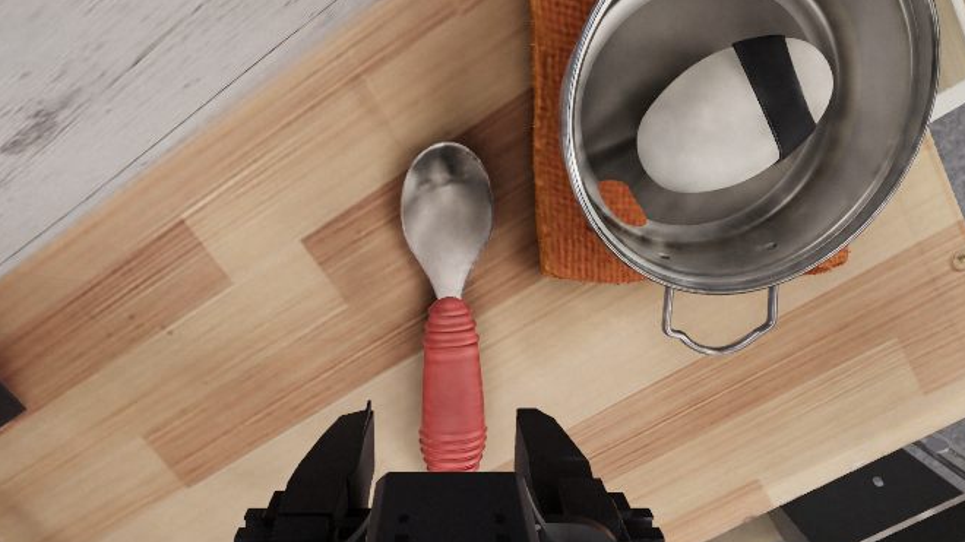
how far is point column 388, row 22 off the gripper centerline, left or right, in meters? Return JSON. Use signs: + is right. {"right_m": -0.02}
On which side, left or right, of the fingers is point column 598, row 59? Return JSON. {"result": "right"}
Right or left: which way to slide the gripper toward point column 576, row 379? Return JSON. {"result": "right"}
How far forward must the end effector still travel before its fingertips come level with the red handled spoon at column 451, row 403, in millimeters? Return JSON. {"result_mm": 20}
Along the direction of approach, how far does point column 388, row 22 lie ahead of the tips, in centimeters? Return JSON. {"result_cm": 4}
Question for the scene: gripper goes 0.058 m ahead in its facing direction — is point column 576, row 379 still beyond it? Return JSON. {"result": false}
